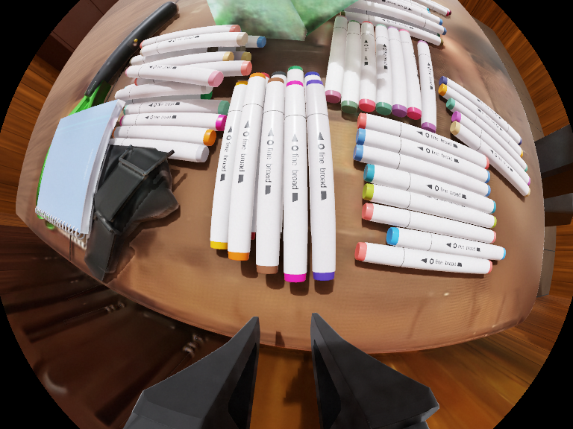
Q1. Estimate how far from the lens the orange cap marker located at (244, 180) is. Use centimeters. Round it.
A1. 13 cm

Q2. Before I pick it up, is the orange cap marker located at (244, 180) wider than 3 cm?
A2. no

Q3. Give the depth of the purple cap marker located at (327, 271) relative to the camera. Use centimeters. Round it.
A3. 12 cm

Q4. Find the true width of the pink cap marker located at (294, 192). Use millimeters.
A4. 15 mm

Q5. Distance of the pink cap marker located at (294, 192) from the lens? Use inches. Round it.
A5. 5 in

